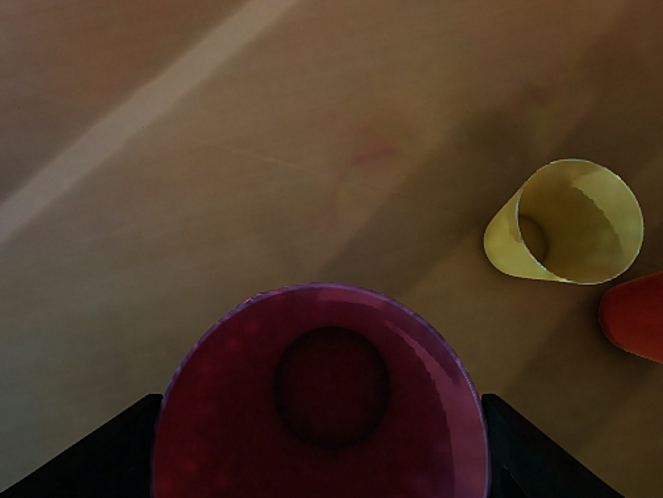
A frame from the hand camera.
what depth is the point at (588,200) at
Tell me briefly. Somewhere near 248 mm.
Estimate how far from the lens the point at (475,423) is. Tell me briefly. About 88 mm.
Judge whether the yellow plastic cup at (574,218) lies more than 400 mm away from the camera. Yes or no? no
